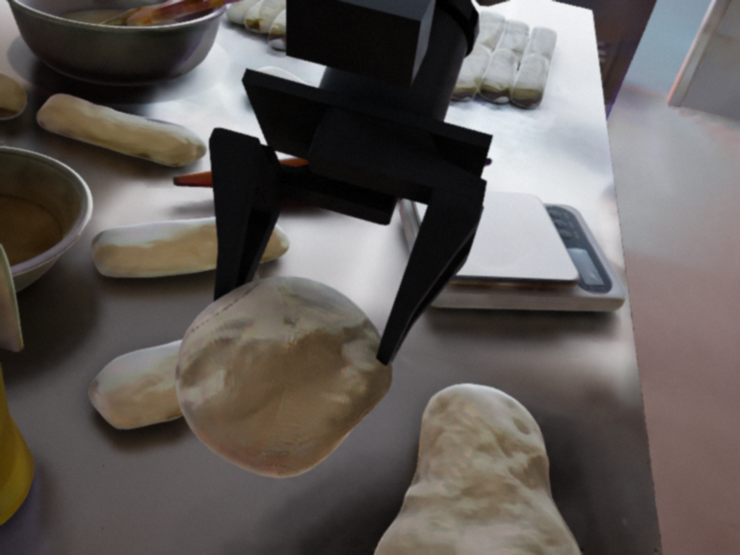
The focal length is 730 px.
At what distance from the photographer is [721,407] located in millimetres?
1709

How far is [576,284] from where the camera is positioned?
1.933 ft

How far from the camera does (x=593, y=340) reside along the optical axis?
0.580m

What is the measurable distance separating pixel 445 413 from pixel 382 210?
0.175m

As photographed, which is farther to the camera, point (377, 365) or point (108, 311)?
point (108, 311)

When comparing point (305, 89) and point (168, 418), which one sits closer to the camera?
point (305, 89)

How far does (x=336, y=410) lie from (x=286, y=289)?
0.059m

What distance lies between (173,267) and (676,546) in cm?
123.9

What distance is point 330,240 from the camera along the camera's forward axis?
62.4 cm

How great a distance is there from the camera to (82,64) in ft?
2.386

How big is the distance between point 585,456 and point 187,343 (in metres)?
0.320

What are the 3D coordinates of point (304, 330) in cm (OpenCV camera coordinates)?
(-2.4, 2.0, 26.8)

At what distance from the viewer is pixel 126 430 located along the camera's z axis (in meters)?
0.444

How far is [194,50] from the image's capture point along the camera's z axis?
2.524ft

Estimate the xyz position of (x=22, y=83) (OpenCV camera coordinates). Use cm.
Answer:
(-35.3, -19.8, 74.1)

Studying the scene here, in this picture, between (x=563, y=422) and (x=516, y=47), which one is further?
(x=516, y=47)

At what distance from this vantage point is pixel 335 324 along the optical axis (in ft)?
0.927
